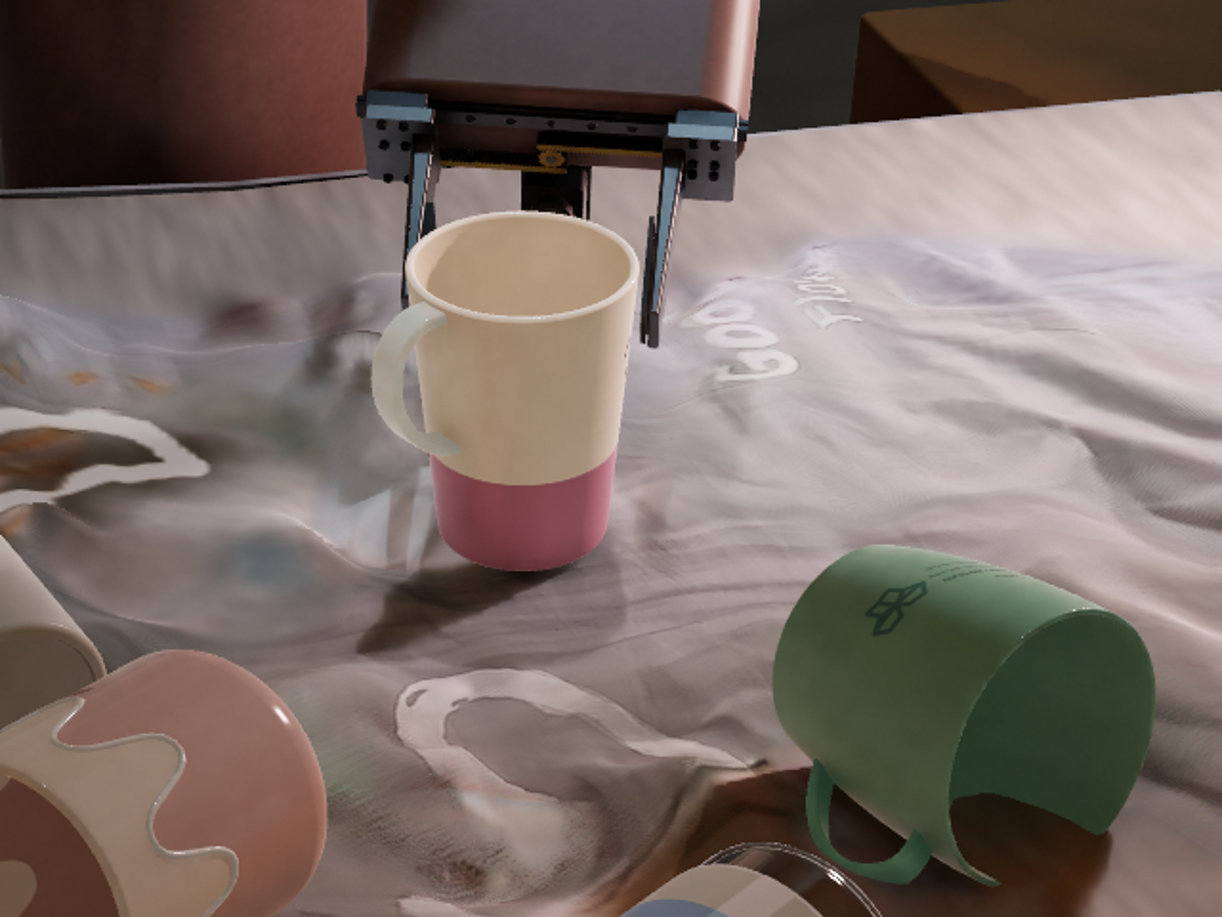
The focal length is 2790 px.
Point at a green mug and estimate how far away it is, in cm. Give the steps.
Position in the image: (921, 723)
Opposite edges: (771, 681), (1139, 773)
Apparent span = √((1139 - 771)² + (773 - 681)²) = 379 px
Physical span ≈ 11.8 cm
Distance from the camera = focal length × physical span / apparent span = 2790 × 11.8 / 379 = 86.9 cm
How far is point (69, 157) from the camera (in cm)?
129.0
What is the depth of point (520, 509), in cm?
97.2
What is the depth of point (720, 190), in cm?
104.5
